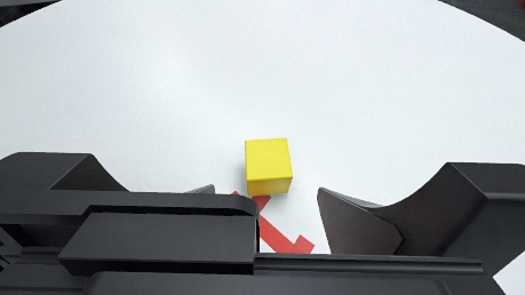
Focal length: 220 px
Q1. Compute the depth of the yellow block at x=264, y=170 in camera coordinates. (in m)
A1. 0.229 metres.

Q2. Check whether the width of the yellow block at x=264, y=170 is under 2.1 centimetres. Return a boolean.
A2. False

